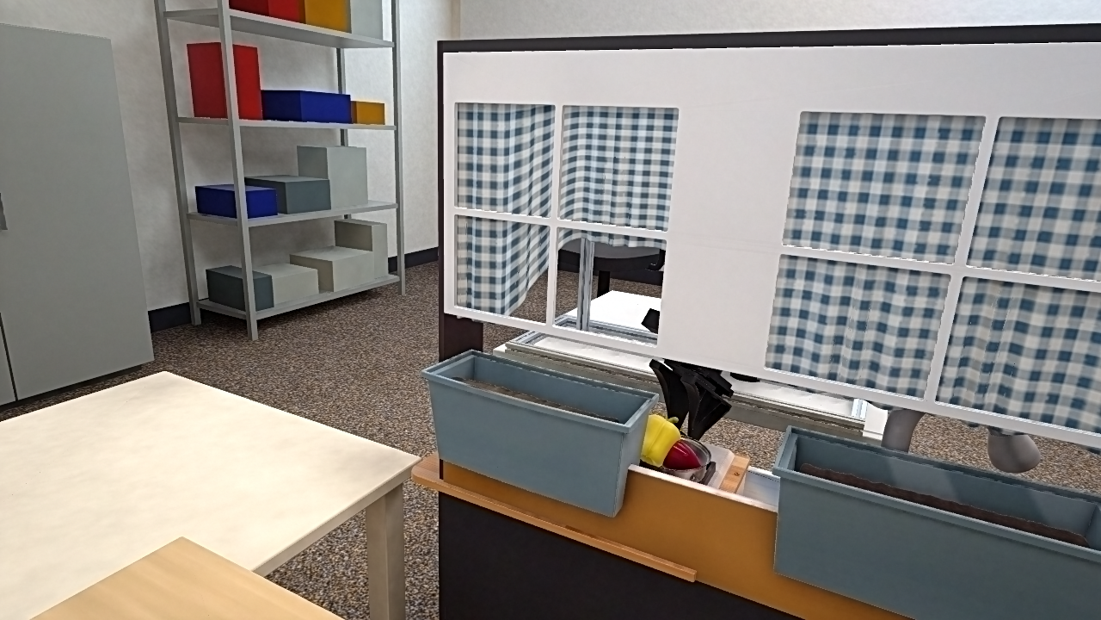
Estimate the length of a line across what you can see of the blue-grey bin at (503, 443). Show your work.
True span ≈ 24.9 cm
Opposite edges: (430, 393), (640, 457)
Span in the image = √((640 − 430)² + (457 − 393)²) = 220 px
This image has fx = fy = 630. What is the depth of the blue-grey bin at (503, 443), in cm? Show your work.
Distance from the camera = focal length × true span ÷ span in the image = 630 × 24.9 ÷ 220 = 71.3 cm
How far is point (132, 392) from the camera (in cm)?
111.2
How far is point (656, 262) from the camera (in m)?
2.696
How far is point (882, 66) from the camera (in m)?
0.492
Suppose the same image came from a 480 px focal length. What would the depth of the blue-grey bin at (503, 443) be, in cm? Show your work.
Distance from the camera = focal length × true span ÷ span in the image = 480 × 24.9 ÷ 220 = 54.3 cm
